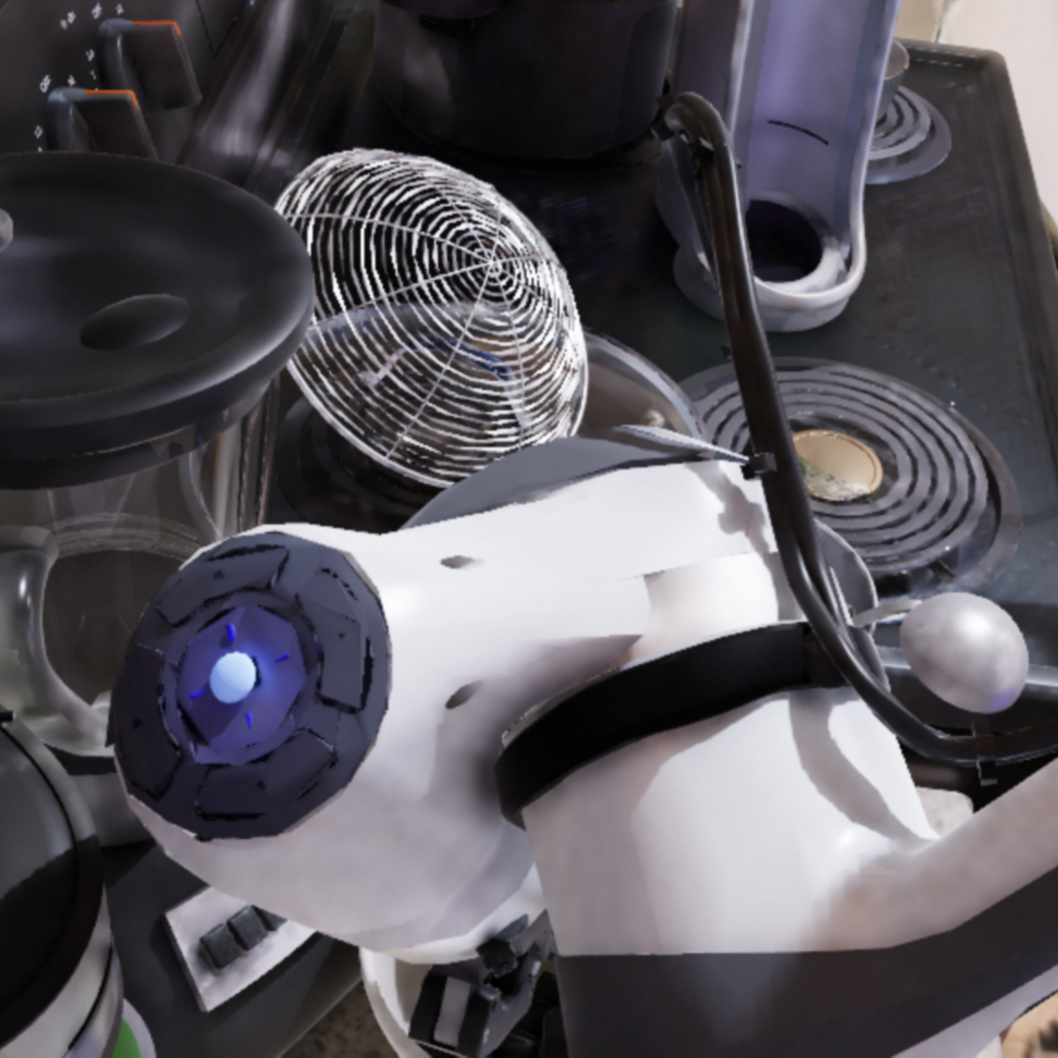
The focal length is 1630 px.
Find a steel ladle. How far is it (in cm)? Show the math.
Position in the image: (976, 632)
Edge pixels: (908, 599), (1019, 695)
Apparent span = √((1019 − 908)² + (695 − 599)²) = 147 px
Real span ≈ 6.2 cm
Depth = focal length × real span ÷ apparent span = 1630 × 6.2 ÷ 147 = 68.7 cm
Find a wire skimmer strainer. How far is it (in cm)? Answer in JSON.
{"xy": [356, 157], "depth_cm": 66.8}
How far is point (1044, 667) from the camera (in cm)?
87.2
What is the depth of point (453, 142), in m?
1.204
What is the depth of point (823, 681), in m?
0.372
